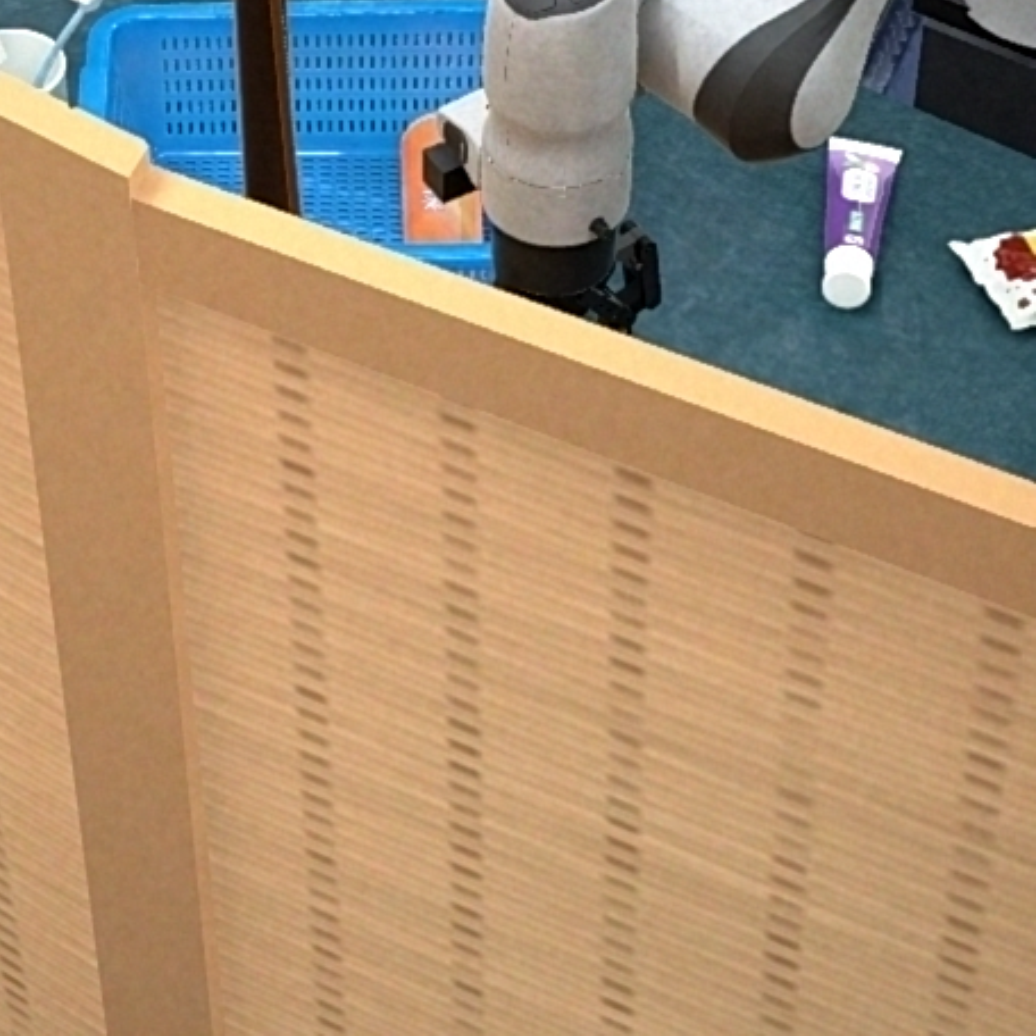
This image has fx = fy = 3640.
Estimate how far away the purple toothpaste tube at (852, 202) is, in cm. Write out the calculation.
Physical size: about 4.2 cm
Edge pixels: (827, 197), (885, 210)
Apparent size = sqrt((885 - 827)^2 + (210 - 197)^2) = 59 px
Depth = focal length * physical size / apparent size = 3640 * 4.2 / 59 = 259.1 cm
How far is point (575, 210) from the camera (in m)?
2.105
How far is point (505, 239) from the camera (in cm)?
214.9
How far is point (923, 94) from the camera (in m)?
2.755
